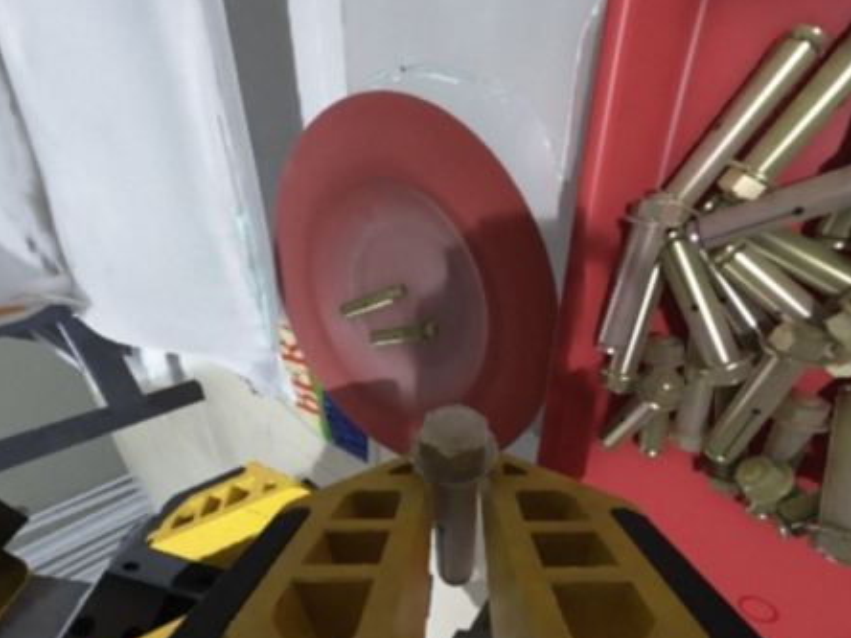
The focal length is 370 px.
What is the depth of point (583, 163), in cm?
12.8
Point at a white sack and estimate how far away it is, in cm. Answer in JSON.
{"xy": [154, 62], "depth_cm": 18.5}
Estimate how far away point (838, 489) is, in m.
0.121
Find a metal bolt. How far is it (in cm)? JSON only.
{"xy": [449, 462], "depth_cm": 7.2}
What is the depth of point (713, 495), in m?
0.177
